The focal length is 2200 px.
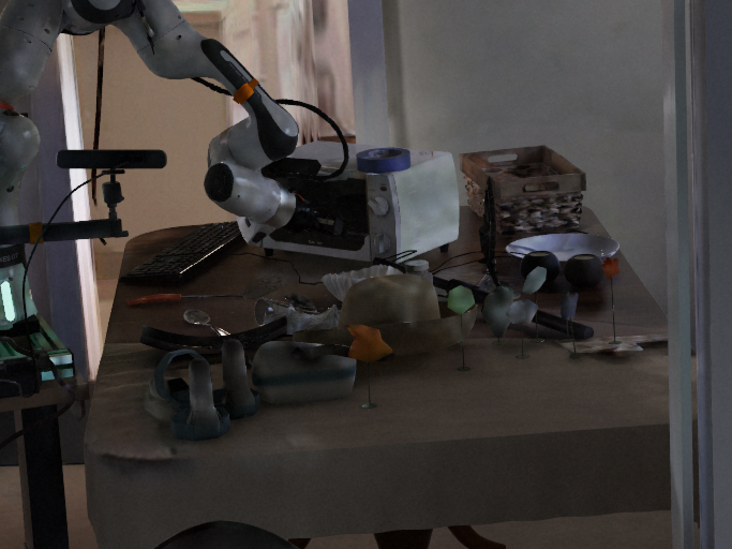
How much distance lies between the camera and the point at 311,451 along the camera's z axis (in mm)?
3354

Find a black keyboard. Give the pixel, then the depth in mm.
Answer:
(218,238), 4617 mm

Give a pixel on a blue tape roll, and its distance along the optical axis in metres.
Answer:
(393, 156), 4.383 metres

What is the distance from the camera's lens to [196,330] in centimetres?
403.6

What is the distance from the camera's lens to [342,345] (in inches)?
142.14

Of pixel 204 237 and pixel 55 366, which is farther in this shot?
pixel 204 237

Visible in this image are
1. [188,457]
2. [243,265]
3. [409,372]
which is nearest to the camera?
[188,457]

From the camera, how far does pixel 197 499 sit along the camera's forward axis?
3358mm

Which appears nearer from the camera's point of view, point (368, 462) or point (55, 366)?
point (368, 462)

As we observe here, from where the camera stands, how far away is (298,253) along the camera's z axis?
4.549 metres

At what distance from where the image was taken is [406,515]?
11.112 ft

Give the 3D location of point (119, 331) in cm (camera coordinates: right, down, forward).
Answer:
(-45.5, 10.6, 406.0)

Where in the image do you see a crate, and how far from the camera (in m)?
(519,195), 4.561 m

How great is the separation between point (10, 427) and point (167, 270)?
5.572 ft

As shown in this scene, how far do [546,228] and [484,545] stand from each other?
2.414ft

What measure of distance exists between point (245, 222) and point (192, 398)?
79.5 cm

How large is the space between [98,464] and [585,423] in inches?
29.75

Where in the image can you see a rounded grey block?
(281, 364)

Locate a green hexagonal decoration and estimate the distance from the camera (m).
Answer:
(462, 298), 3.671 m

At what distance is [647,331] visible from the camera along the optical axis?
3.859m

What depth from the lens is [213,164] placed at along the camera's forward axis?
13.279 ft

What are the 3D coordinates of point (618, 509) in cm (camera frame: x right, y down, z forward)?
(39.1, 36.4, 340.7)
